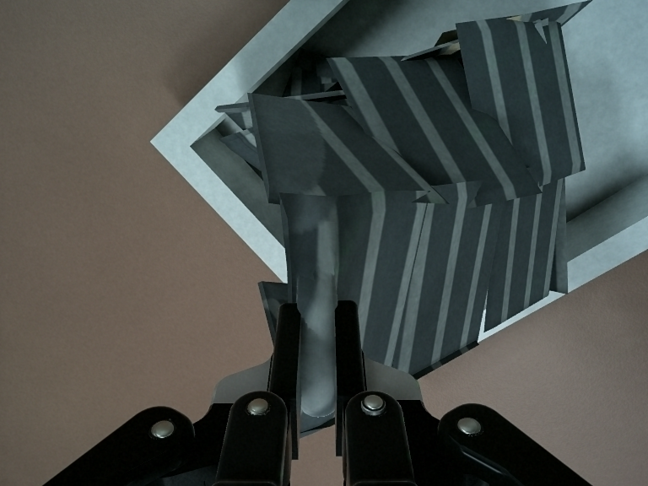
Query: Estimate depth: the point at x=443, y=199.
Result: 210 mm
Query: How far into the scene is the point at x=631, y=436, counting from the camera?
Result: 527 mm
Query: Which of the point at x=105, y=17 and the point at x=256, y=475 is the camera farther from?
Result: the point at x=105, y=17
Query: How much distance lies between the point at x=210, y=241 and the point at x=105, y=17, point to point?
Result: 202 mm
Query: Which one's nearer, the point at x=633, y=97 or the point at x=210, y=241?
Result: the point at x=633, y=97
Query: I want to know how far the point at x=105, y=454 is from the camera.
Result: 105 mm
Query: How far is the point at x=631, y=436 from the point at x=633, y=97?
Result: 321 mm
